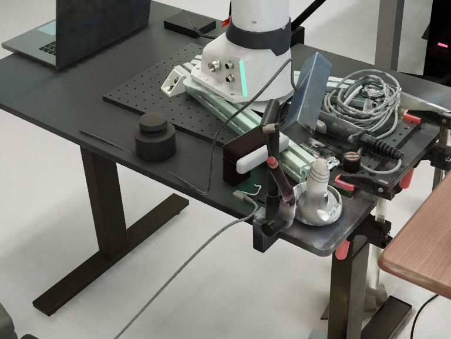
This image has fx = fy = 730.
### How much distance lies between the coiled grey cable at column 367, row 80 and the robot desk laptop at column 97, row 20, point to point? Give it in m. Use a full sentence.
The coiled grey cable at column 367, row 80 and the robot desk laptop at column 97, row 20 sit about 0.66 meters from each other.

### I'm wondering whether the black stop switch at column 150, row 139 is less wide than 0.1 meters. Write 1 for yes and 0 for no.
1

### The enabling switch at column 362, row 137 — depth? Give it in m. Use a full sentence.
In camera coordinates, the enabling switch at column 362, row 137 has a depth of 1.36 meters.

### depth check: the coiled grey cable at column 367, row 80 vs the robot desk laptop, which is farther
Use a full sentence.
In this photo, of the coiled grey cable at column 367, row 80 and the robot desk laptop, the more distant one is the robot desk laptop.

